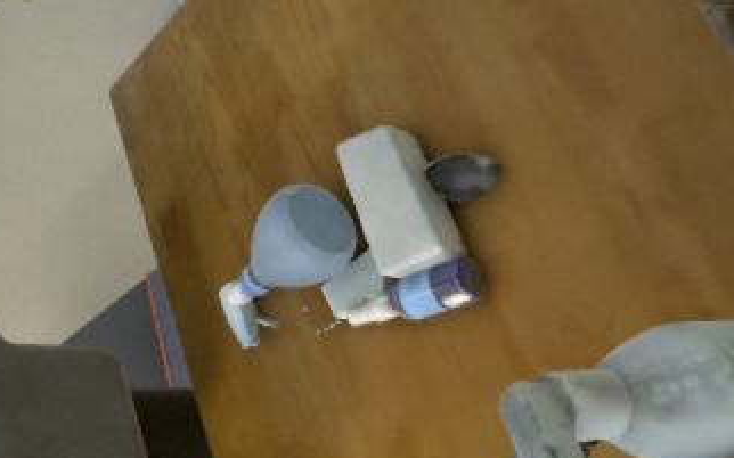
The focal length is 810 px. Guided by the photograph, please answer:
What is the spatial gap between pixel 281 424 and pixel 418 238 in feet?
0.833

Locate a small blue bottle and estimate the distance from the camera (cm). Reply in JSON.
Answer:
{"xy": [450, 283], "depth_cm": 65.3}

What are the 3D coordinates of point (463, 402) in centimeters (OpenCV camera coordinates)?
(7.9, 14.3, 67.2)

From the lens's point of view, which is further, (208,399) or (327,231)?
(208,399)

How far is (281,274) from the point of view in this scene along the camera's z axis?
0.719 metres

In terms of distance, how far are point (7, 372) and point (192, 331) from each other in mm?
218

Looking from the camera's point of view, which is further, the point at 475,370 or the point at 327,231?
the point at 327,231

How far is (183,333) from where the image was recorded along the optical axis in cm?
89.3

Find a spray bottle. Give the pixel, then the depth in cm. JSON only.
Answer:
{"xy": [714, 415], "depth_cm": 34.7}

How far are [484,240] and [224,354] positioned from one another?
0.322 m

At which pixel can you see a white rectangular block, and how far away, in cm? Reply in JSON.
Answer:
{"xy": [402, 233], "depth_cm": 67.8}

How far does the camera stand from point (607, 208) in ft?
2.066

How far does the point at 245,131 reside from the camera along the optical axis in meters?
0.874

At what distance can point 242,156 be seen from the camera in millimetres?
871

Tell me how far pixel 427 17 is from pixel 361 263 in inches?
8.97

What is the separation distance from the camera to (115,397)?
2.676 ft

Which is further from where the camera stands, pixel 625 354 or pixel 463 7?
pixel 463 7

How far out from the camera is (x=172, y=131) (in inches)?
37.46

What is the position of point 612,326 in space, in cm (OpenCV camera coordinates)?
(17.7, 7.3, 61.3)

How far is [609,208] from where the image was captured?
0.629 metres
